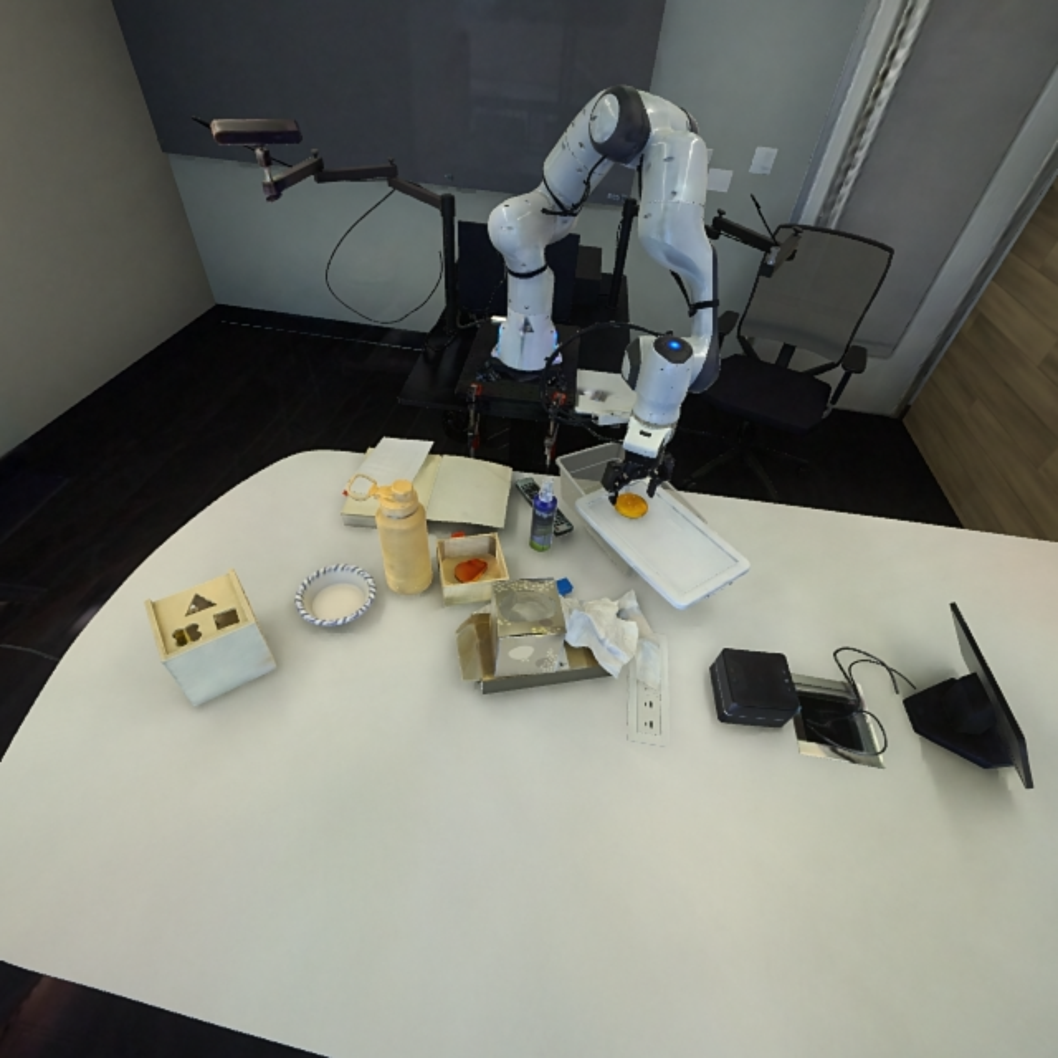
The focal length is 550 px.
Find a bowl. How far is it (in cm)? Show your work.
Pixel: (324, 600)
Opposite edges: (296, 604), (375, 585)
Size in pixels = sqrt((375 - 296)**2 + (604 - 585)**2) = 81 px
Real size ~ 14.9 cm
Distance from the camera = focal length * real size / size in pixels = 550 * 14.9 / 81 = 101.2 cm
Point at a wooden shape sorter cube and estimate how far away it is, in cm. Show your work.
Pixel: (222, 609)
Opposite edges: (186, 589), (230, 689)
Size in pixels = sqrt((230 - 186)**2 + (689 - 589)**2) = 109 px
Real size ~ 18.7 cm
Distance from the camera = focal length * real size / size in pixels = 550 * 18.7 / 109 = 94.4 cm
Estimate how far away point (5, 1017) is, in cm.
119.5
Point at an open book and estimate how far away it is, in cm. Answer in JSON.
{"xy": [448, 485], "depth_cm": 132.6}
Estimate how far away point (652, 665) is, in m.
1.05
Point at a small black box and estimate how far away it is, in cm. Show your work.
Pixel: (738, 676)
Opposite edges: (752, 725), (758, 651)
Size in pixels = sqrt((758 - 752)**2 + (725 - 651)**2) = 74 px
Real size ~ 13.0 cm
Distance from the camera = focal length * real size / size in pixels = 550 * 13.0 / 74 = 96.6 cm
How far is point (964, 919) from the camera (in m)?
0.79
